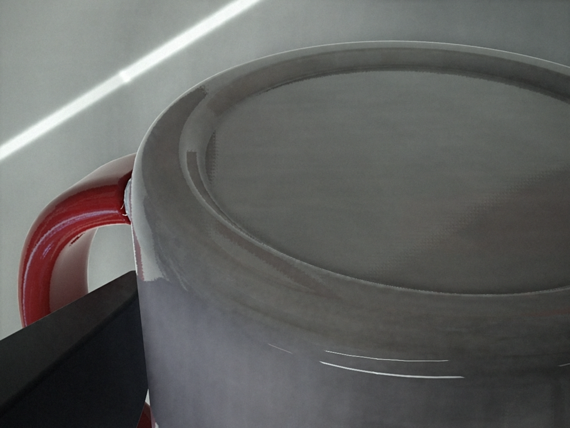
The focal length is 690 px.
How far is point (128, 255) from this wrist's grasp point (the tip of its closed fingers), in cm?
9.0

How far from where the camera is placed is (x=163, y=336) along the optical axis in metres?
0.07

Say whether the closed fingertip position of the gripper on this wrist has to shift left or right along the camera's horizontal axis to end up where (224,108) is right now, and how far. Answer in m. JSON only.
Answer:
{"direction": "left", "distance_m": 0.025}

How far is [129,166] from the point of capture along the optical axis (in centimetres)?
11.2

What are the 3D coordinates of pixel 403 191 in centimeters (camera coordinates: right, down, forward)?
(1.3, -0.3, 7.7)

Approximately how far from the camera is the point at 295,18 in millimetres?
157

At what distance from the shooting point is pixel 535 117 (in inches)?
3.62

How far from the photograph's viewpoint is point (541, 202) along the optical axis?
7.4 cm

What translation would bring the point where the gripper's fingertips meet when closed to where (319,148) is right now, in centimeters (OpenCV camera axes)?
(-1.2, -2.3, -2.5)

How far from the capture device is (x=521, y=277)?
6.3 cm

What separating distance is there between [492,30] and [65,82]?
0.10 metres

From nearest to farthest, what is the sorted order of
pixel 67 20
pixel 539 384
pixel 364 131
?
1. pixel 539 384
2. pixel 364 131
3. pixel 67 20

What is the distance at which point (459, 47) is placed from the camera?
10.8 cm

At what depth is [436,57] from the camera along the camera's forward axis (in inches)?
4.21

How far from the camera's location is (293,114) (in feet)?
0.30

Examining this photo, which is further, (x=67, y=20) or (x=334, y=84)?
(x=67, y=20)

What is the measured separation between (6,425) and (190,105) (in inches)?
1.76

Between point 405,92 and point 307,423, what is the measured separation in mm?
54

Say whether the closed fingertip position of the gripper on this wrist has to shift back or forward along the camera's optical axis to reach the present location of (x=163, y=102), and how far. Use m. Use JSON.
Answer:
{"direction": "forward", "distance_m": 0.055}

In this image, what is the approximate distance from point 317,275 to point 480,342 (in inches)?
0.59

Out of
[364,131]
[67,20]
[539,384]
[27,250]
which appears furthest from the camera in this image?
[67,20]

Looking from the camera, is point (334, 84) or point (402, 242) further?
point (334, 84)

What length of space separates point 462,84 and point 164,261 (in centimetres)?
5.6

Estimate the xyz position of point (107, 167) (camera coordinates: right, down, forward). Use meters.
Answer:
(-0.031, -0.008, 0.118)

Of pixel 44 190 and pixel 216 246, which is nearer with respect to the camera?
pixel 216 246

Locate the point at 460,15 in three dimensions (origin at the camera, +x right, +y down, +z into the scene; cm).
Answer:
(4.0, -4.5, 15.5)

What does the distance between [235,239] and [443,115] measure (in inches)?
1.60
